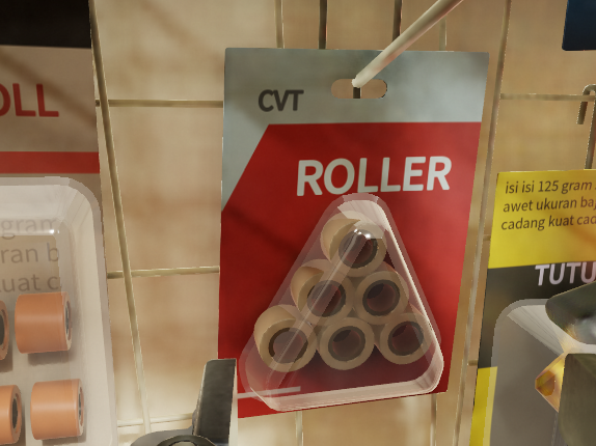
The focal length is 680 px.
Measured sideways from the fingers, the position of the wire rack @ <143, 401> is 70mm to the left.
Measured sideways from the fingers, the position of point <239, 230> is 40mm to the left.
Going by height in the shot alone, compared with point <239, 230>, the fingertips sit lower.
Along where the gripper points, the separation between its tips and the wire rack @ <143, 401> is 37mm.
